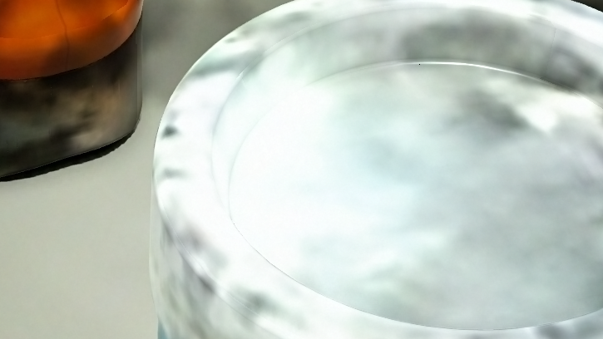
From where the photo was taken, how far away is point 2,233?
2.650 feet

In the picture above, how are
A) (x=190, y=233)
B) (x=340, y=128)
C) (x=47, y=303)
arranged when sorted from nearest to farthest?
(x=190, y=233), (x=340, y=128), (x=47, y=303)

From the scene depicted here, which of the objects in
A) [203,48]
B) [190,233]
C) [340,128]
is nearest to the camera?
[190,233]

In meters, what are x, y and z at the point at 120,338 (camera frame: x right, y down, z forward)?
(-0.048, 0.045, 0.779)

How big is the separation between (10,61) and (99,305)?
7.0 centimetres

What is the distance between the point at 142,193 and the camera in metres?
0.82

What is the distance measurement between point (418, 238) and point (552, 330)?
0.04 metres

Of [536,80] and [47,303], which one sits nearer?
[536,80]

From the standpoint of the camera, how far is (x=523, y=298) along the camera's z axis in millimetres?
506

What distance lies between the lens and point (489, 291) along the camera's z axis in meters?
0.51

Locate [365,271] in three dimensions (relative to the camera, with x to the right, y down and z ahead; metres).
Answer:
(0.011, 0.018, 0.510)

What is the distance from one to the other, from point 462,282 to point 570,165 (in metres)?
0.04

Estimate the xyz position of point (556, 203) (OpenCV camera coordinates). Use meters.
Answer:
(0.046, 0.006, 0.525)

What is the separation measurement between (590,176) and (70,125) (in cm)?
31.1

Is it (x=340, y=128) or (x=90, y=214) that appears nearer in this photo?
(x=340, y=128)

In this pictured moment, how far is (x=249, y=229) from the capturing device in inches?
20.33

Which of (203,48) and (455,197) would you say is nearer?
(455,197)

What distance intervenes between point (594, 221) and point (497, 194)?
0.059 ft

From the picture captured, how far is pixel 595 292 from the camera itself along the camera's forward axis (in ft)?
1.67

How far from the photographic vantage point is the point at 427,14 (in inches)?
21.72

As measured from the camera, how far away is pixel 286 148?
21.01 inches

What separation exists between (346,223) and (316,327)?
0.04m

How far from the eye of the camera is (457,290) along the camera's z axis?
0.51 meters
